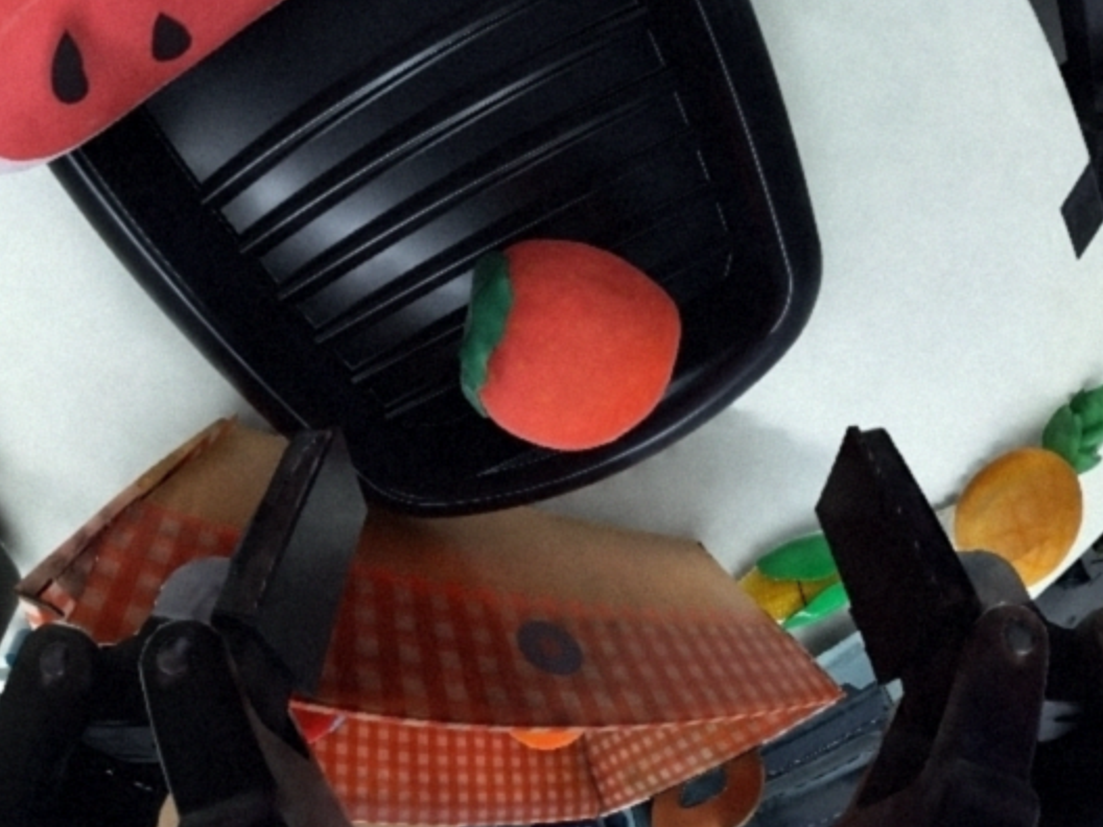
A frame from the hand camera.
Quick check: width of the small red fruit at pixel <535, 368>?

5.0 centimeters

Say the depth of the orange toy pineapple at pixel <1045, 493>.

24.3 centimeters

